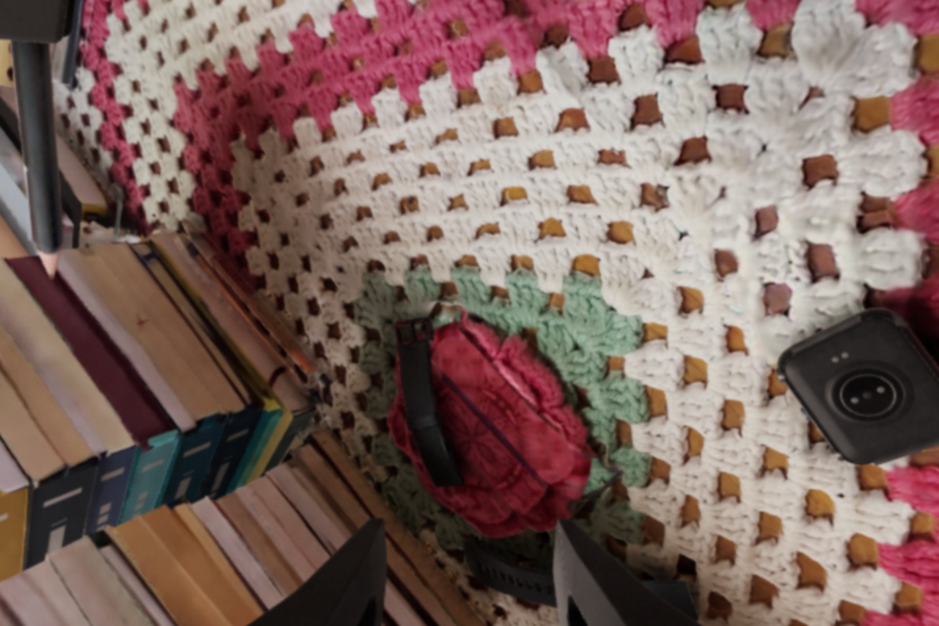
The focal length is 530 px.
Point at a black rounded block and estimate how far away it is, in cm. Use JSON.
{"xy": [884, 364], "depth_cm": 15.7}
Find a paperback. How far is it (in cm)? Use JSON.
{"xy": [184, 546], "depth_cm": 23.7}
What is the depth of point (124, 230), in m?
0.403
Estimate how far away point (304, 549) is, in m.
0.267
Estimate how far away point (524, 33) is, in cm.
20.1
